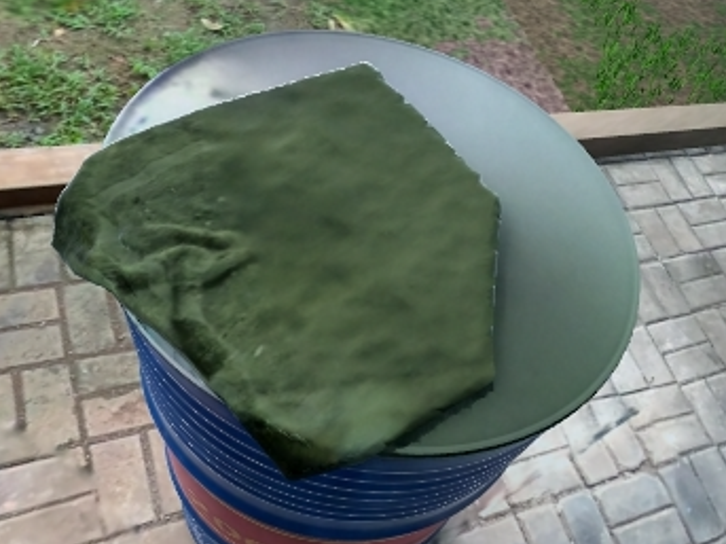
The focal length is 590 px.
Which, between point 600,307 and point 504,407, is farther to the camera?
point 600,307

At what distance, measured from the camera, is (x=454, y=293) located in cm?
53.7

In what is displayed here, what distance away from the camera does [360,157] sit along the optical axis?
0.62 m

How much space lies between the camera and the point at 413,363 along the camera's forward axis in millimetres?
493

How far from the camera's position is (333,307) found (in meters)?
0.50

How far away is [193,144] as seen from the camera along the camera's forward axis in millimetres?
593

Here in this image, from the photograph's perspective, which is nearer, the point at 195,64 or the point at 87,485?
the point at 195,64

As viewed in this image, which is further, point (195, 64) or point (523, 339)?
point (195, 64)

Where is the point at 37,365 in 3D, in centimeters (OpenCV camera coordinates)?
(-71.0, 21.4, 135.9)

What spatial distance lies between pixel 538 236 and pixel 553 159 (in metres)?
0.14

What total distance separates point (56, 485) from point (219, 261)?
977mm

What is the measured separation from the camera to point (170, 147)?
58.8 centimetres

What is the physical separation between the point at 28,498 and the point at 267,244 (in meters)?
1.00

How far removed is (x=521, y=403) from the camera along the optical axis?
505 millimetres

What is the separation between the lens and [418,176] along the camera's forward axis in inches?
24.21

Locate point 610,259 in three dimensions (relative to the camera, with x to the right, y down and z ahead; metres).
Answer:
(0.280, -0.013, 0.638)

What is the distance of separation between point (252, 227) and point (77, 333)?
1.06m
